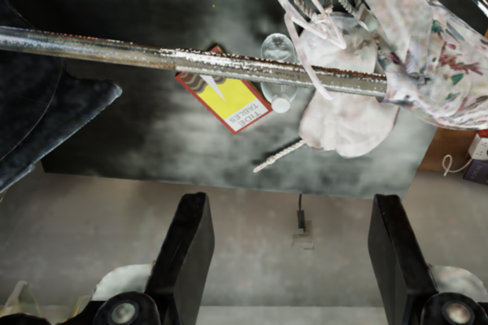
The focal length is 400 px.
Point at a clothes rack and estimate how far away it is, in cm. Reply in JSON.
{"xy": [39, 41], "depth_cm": 31.9}
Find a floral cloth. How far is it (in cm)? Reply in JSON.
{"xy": [409, 52], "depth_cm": 36.1}
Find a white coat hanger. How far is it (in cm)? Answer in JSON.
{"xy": [290, 9], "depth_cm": 39.2}
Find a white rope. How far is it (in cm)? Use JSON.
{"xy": [318, 17], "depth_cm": 57.9}
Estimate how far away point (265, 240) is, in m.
1.306
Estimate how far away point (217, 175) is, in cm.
99.4
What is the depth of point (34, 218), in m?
1.279
